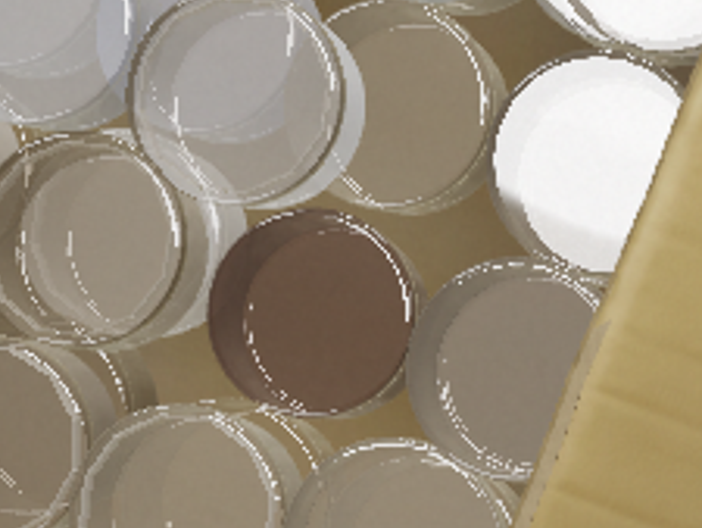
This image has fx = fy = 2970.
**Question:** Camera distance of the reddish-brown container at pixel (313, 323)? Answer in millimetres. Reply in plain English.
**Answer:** It's roughly 1327 mm from the lens.

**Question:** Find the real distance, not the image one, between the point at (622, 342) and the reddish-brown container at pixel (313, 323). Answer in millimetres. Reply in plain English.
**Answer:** Close to 264 mm.

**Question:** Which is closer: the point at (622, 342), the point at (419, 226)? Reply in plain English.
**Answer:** The point at (622, 342) is closest.

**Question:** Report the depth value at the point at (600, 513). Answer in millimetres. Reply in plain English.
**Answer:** 1095 mm.

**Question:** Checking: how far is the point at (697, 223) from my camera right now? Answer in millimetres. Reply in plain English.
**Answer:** The depth is 1090 mm.

